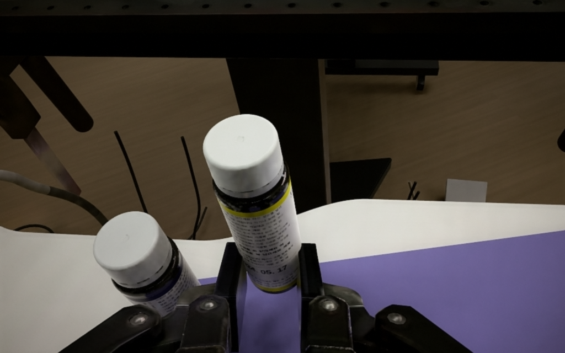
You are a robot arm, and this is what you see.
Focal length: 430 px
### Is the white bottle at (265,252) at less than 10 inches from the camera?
yes

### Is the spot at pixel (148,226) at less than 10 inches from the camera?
yes

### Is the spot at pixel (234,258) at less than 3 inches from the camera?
no

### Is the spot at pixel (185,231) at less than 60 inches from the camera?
yes

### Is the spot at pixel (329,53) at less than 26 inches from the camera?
yes

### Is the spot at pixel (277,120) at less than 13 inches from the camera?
no

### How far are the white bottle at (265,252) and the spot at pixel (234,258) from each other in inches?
0.6 inches

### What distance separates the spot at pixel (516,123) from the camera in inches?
47.7 inches

